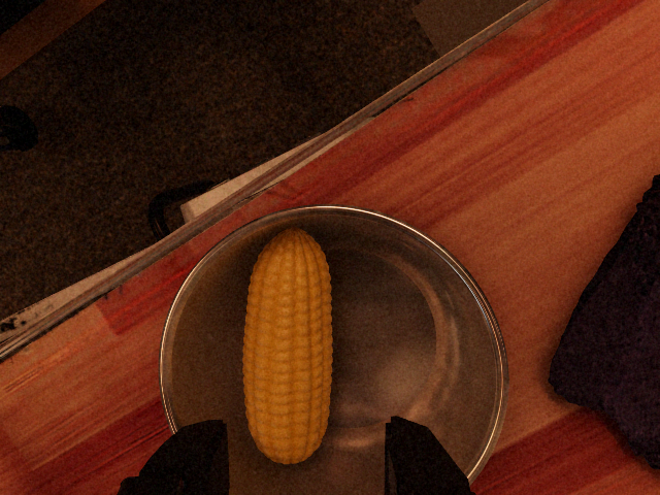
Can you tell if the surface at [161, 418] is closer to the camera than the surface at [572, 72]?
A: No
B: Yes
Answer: A
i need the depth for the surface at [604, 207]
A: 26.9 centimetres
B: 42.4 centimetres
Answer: A
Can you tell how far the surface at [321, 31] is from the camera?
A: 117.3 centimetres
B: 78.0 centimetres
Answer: B
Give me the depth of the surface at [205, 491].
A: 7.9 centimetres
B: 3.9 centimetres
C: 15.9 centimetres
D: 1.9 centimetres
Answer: C
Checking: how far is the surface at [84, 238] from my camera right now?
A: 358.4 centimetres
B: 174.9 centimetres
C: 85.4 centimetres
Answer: C
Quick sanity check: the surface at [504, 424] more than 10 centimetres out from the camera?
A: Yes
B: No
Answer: A
